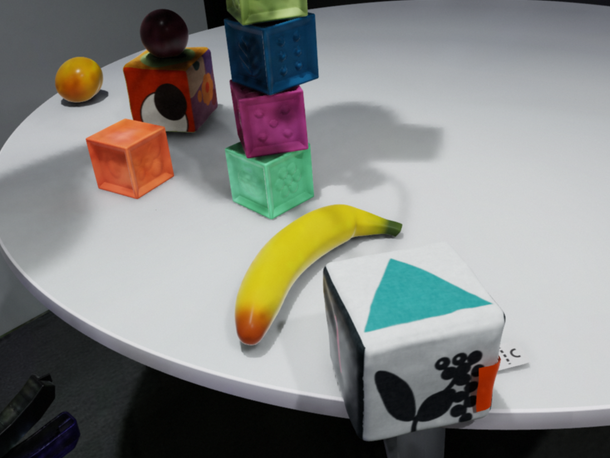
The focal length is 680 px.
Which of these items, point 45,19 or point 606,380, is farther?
point 45,19

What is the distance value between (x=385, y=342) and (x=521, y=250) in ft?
0.77

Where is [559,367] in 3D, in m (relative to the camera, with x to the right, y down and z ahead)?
(0.157, 0.085, 0.417)

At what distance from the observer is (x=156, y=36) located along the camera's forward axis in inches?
28.52

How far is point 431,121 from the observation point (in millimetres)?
756

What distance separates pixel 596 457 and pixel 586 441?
3.8 cm

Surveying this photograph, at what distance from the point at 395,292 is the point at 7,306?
1495 millimetres

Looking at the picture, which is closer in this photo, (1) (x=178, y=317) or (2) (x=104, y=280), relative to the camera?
(1) (x=178, y=317)

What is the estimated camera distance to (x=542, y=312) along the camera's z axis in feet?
1.52

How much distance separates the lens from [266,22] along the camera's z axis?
54.4 cm

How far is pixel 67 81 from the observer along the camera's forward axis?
854 millimetres

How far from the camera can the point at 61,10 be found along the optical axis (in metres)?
1.51

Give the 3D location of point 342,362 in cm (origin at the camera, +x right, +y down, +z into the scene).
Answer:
(2.1, 7.5, 38.2)

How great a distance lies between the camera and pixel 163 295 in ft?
1.68

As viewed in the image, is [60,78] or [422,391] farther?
[60,78]

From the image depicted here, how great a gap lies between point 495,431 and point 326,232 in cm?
94.5

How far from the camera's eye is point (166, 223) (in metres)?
0.60
